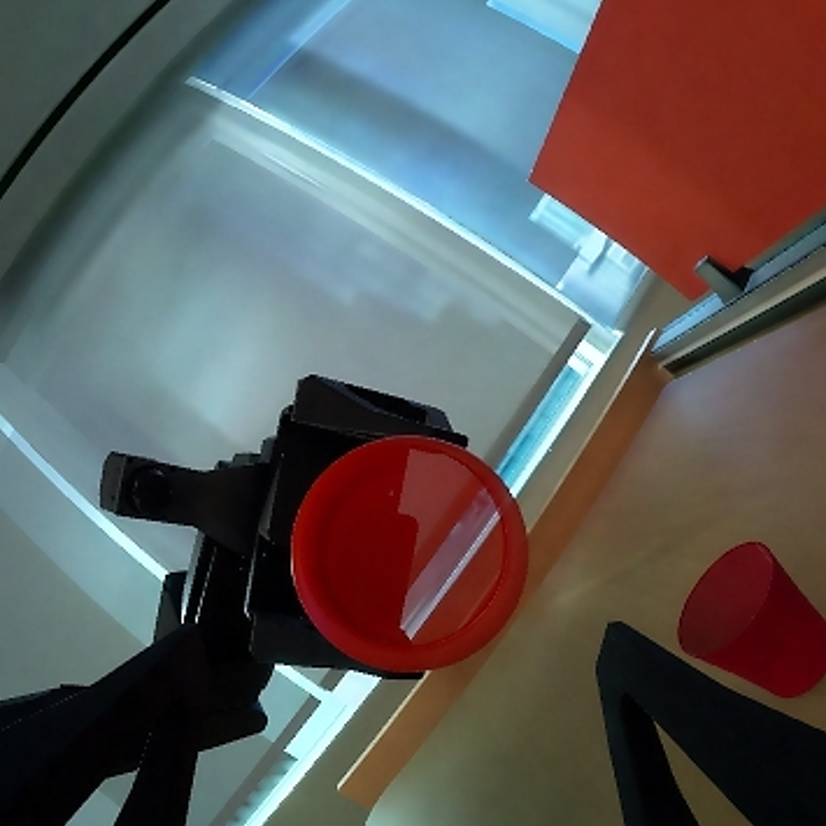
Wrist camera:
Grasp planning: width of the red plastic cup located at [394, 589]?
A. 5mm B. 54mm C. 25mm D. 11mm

B. 54mm

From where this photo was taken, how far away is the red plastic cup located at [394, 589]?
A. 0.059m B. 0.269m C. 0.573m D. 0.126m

D. 0.126m

